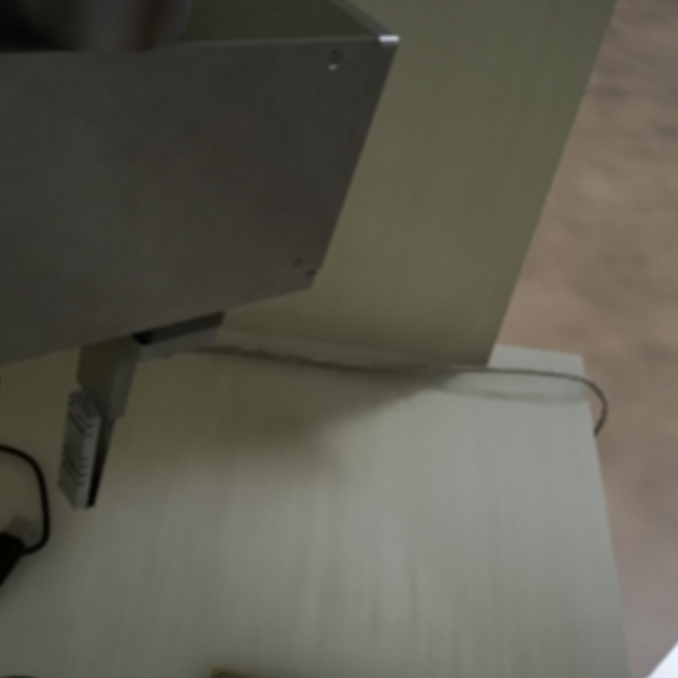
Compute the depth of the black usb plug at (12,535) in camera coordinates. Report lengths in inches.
17.8
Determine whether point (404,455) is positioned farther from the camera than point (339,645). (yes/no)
yes
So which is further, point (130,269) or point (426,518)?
point (426,518)
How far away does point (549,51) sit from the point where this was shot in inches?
17.8
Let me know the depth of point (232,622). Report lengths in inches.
17.4
